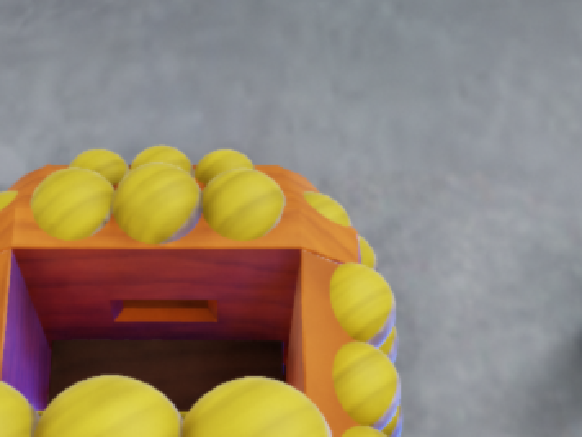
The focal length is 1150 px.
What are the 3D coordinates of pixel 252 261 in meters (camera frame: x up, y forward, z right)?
(-0.006, 0.164, -0.005)

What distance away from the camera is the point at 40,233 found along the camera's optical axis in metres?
0.160

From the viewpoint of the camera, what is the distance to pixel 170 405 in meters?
0.098

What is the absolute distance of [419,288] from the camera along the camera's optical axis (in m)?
0.213

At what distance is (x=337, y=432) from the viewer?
0.152 m

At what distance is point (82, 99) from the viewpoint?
229 mm

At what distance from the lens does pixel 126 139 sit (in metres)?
0.225

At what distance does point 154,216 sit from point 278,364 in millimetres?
41

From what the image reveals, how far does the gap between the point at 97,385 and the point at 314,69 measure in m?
0.148

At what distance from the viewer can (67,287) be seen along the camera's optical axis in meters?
0.171

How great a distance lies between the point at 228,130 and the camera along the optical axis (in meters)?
0.228

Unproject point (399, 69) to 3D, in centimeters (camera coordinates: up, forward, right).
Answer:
(3.0, 23.6, 2.2)

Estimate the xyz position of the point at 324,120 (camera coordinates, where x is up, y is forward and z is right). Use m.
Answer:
(0.019, 0.230, 0.007)

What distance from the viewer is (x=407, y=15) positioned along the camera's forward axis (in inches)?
9.55
